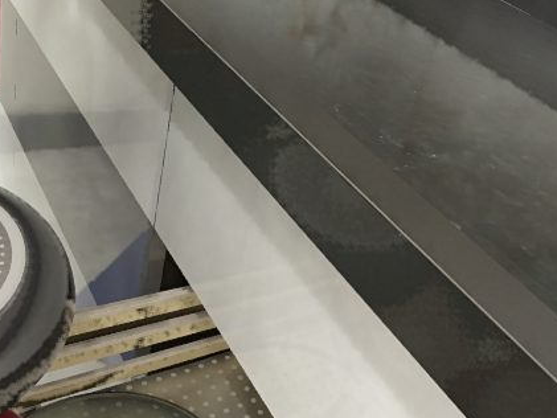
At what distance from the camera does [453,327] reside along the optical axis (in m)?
0.296

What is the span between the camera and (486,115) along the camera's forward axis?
517 mm

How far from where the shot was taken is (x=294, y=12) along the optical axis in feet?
2.082

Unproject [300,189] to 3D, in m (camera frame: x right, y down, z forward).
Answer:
(0.014, -0.012, 0.389)

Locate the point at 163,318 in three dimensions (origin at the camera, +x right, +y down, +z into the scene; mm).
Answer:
(-118, 113, 709)

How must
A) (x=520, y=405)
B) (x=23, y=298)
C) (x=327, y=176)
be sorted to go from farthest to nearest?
(x=23, y=298), (x=327, y=176), (x=520, y=405)

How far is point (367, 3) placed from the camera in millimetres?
728

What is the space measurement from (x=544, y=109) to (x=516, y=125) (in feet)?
0.224

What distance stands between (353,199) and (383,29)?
36.3 centimetres

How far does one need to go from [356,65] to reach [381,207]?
24.7 centimetres

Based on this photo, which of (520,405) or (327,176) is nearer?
(520,405)

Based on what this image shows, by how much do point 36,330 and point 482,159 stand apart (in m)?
0.329

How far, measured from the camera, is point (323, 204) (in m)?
0.371

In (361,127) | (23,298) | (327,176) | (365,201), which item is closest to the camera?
(365,201)

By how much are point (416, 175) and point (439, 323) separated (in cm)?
12.6

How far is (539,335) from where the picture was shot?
0.272 m

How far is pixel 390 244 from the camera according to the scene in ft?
1.067

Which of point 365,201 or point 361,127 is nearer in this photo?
point 365,201

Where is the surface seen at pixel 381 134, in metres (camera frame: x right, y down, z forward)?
(0.071, -0.052, 0.444)

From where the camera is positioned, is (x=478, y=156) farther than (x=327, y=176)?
Yes

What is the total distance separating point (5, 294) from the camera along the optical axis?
0.472 metres

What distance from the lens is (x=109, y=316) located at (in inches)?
25.05

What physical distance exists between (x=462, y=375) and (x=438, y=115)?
0.251m
